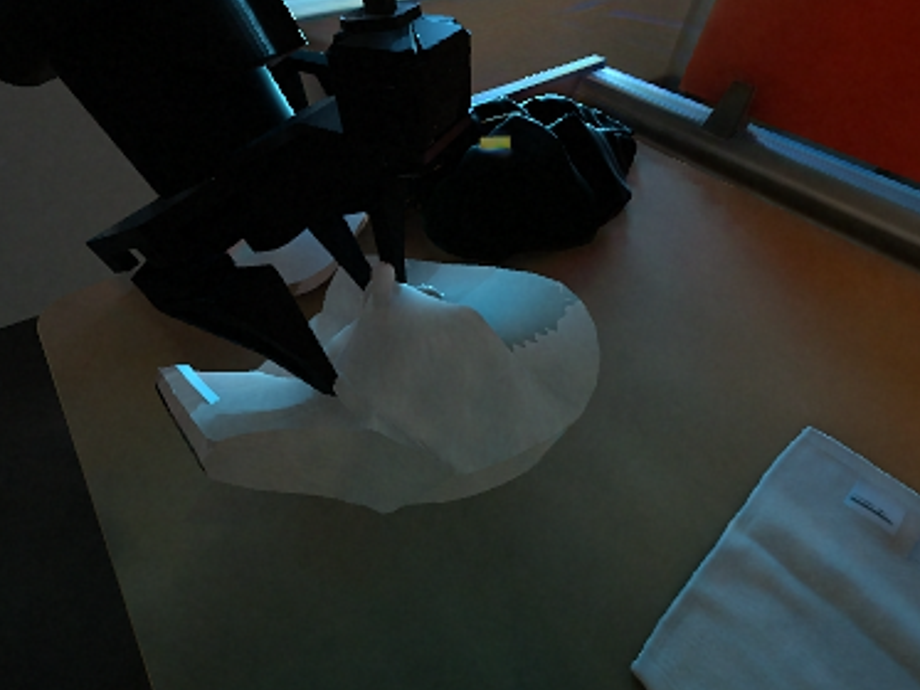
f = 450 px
1. Any idea how wide the crumpled black fabric at column 516, row 168 is?
Options: 16.2 inches | 7.7 inches
7.7 inches
